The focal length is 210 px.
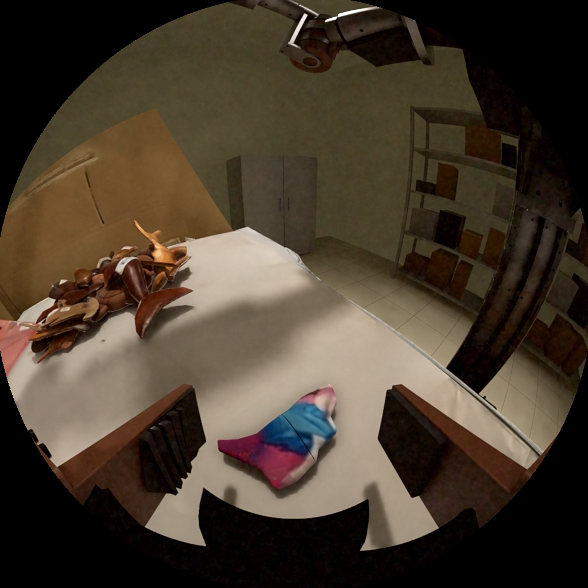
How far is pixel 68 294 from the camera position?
0.606 ft

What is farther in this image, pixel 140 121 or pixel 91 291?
pixel 140 121

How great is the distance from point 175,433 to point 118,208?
0.562 meters

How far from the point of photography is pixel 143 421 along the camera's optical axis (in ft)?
0.127

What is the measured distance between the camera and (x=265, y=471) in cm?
7.9

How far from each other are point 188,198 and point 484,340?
2.871 ft

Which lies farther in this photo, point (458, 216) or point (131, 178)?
point (458, 216)

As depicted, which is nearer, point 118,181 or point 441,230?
point 118,181

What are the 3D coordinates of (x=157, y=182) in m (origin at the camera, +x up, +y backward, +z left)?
(0.275, -0.380, 0.339)

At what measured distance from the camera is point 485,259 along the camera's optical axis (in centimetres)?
119.3

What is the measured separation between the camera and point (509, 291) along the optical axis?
293 mm

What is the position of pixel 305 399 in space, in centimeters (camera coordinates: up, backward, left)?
(-6.7, -11.8, -0.7)

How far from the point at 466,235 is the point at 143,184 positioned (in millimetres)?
2017

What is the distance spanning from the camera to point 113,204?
0.333 m

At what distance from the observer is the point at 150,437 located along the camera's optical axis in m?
0.034

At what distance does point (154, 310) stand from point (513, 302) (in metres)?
0.643

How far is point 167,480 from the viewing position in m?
0.033
